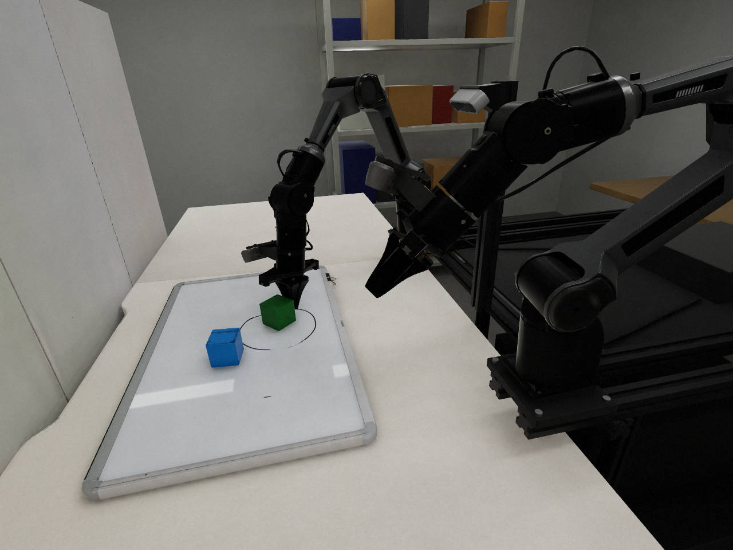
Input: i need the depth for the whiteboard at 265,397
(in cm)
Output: 61.6 cm
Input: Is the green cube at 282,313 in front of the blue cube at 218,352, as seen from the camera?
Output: No
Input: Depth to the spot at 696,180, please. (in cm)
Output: 41.8 cm
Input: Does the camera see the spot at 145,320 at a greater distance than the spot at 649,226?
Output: Yes
